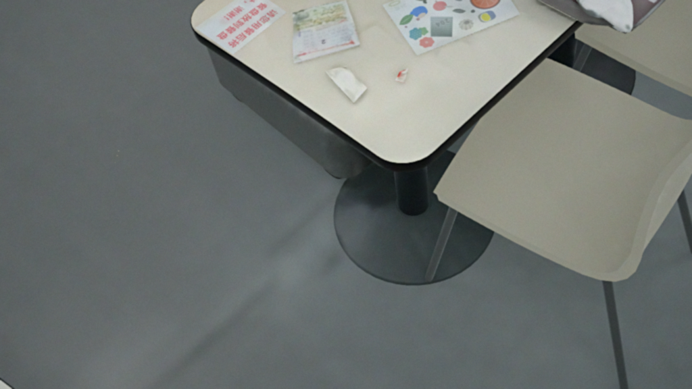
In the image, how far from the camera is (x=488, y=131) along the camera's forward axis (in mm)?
1668

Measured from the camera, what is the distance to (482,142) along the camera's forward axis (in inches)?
65.16

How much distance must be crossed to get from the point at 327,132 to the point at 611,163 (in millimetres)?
690

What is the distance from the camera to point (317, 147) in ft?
6.804

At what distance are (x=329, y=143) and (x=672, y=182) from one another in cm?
91.2

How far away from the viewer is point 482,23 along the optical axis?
1.426m

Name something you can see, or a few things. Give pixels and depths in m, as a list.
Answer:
- flat rectangular packet (329, 19): 1.475 m
- dark serving tray (579, 13): 1.385 m

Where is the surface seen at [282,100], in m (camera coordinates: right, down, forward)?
(-0.164, -0.240, 2.057)

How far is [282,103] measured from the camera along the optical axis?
2.065m

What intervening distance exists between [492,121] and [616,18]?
390 mm

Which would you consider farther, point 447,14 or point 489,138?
point 489,138

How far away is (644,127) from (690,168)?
27.0 centimetres

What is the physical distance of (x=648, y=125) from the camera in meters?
1.652

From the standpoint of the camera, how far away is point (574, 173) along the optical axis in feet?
5.267

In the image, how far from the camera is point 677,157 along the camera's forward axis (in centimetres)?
117.8

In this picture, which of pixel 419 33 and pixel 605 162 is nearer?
pixel 419 33

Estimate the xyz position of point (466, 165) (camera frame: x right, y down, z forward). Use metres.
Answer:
(0.245, -0.060, 1.628)

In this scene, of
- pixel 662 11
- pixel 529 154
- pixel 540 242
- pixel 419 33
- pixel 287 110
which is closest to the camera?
pixel 419 33
